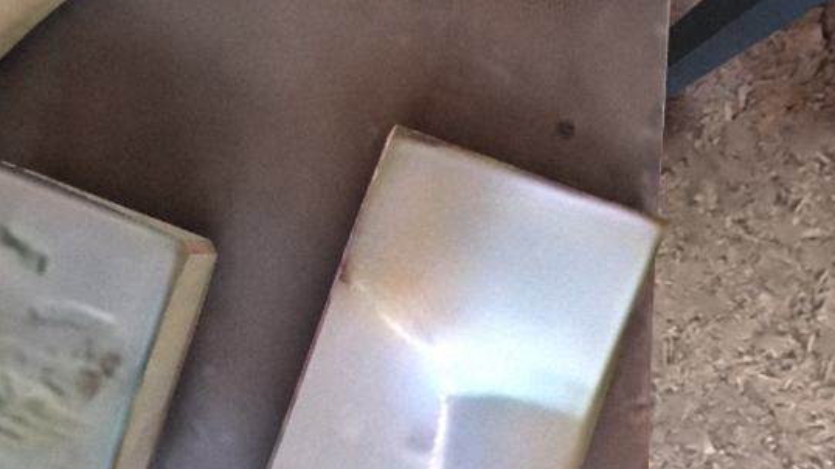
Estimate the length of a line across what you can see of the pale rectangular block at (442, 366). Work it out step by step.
Real span ≈ 8.5 cm
Opposite edges: (319, 322), (595, 421)
Span in pixels = sqrt((595 - 319)^2 + (421 - 322)^2) = 293 px
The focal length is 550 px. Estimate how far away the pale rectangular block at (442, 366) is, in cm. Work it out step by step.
Depth = focal length * real span / span in pixels = 550 * 8.5 / 293 = 16.0 cm
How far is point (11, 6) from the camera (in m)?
0.150
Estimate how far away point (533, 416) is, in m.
0.159
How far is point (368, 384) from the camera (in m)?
0.157
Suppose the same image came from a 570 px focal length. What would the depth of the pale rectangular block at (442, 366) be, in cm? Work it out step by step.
Depth = focal length * real span / span in pixels = 570 * 8.5 / 293 = 16.5 cm
